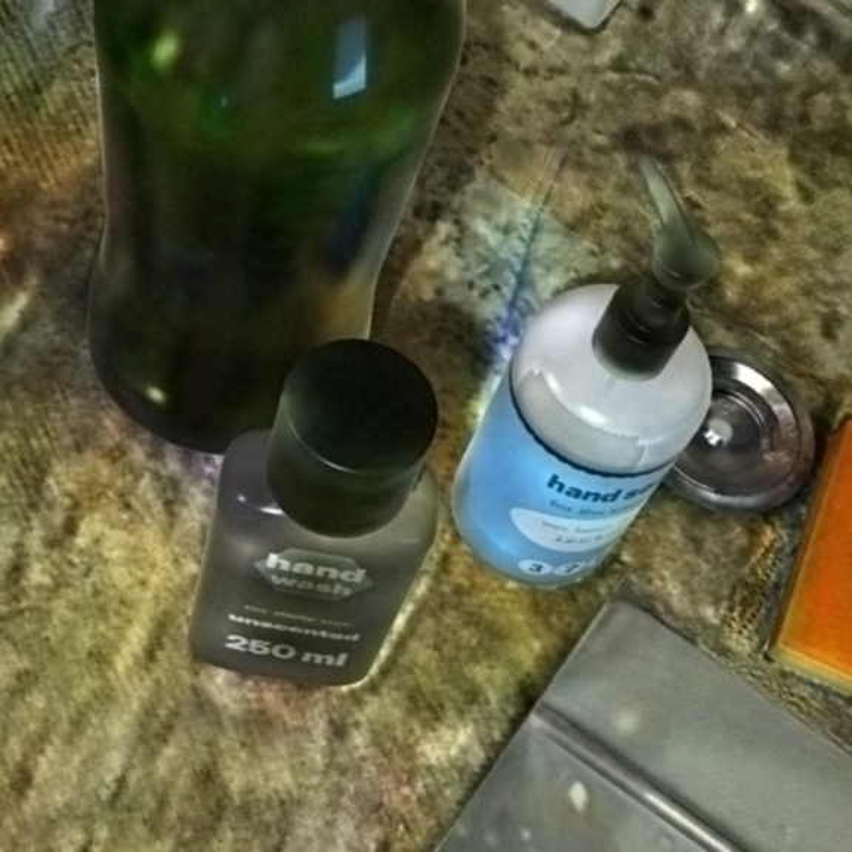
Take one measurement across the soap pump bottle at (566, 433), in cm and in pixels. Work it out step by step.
Physical size ≈ 6.5 cm
Edges: (494, 393), (657, 485)
Size in pixels = √((657 - 494)² + (485 - 393)²) = 187 px
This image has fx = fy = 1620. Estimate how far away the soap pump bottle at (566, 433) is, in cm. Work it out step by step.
Depth = focal length · physical size / size in pixels = 1620 · 6.5 / 187 = 56.3 cm
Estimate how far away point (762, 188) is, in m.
0.631
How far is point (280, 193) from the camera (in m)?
0.477
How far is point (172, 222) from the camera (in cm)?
50.6
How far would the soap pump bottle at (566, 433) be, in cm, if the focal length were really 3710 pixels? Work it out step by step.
Depth = focal length · physical size / size in pixels = 3710 · 6.5 / 187 = 129.0 cm
